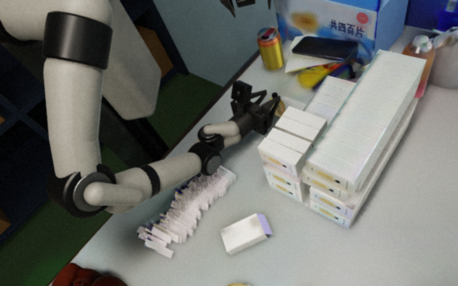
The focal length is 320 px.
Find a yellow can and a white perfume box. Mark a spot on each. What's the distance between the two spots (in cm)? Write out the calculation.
Yellow can: at (277, 60), depth ≈ 96.3 cm
White perfume box: at (247, 228), depth ≈ 70.2 cm
Difference in the image plane ≈ 44.2 cm
Depth difference = 96.3 − 70.2 = 26.1 cm
Distance = √(difference in the image plane² + depth difference²) = √(44.2² + 26.1²) = 51.3 cm
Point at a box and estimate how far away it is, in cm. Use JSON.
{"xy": [333, 91], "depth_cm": 75.8}
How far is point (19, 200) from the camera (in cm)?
187.1
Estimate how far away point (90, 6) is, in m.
0.437
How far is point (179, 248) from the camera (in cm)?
75.4
